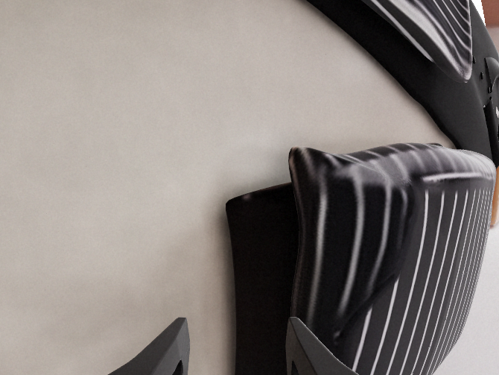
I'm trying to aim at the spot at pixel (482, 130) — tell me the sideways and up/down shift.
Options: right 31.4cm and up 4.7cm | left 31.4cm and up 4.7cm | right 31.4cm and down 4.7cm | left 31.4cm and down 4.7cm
right 31.4cm and up 4.7cm
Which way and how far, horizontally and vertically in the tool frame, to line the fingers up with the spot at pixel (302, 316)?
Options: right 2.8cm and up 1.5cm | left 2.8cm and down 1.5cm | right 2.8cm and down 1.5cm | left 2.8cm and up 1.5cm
right 2.8cm and down 1.5cm
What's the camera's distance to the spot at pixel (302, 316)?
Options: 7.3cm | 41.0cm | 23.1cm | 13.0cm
13.0cm
